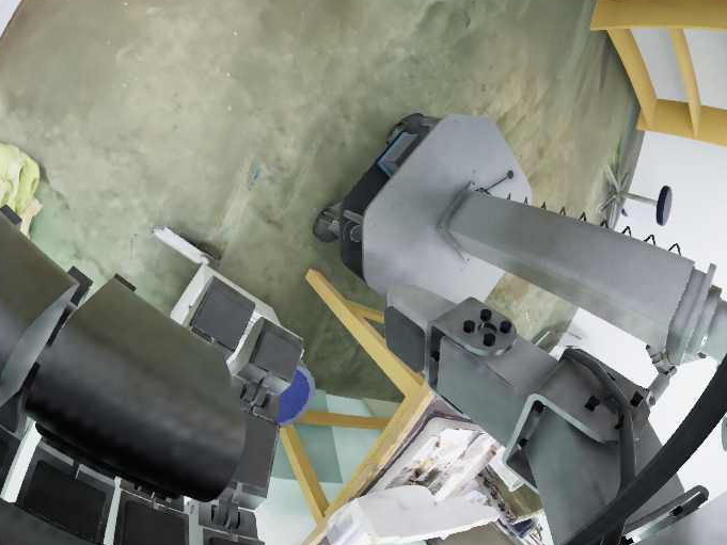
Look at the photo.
Does the camera see the point at (x=590, y=299) at a greater distance than the point at (x=410, y=316)?
Options: No | Yes
=> Yes
Does the camera see the point at (x=568, y=485) at a greater distance than the point at (x=199, y=304)?
Options: No | Yes
=> No
Does the camera see the point at (x=472, y=241) at a greater distance than the point at (x=708, y=275)?
Options: Yes | No
=> Yes
So is the point at (x=98, y=421) further from the camera than 4 centimetres, would you say?
Options: No | Yes
=> No
how far the point at (x=199, y=304) from the point at (x=472, y=241)
Options: 120.8 centimetres | 183.0 centimetres | 277.1 centimetres | 79.8 centimetres
=> 79.8 centimetres
